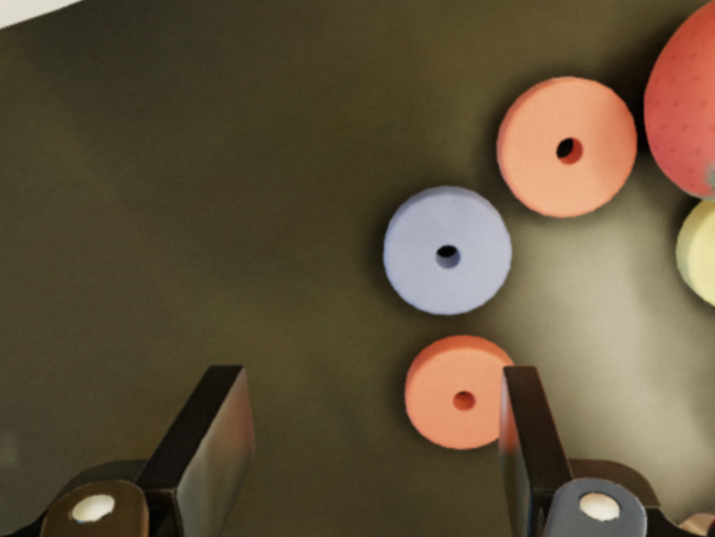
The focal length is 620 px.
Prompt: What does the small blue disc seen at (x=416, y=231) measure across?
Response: 3.6 cm

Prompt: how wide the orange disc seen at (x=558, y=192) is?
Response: 3.8 cm

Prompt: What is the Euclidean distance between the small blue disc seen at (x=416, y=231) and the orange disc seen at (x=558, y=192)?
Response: 4.1 cm

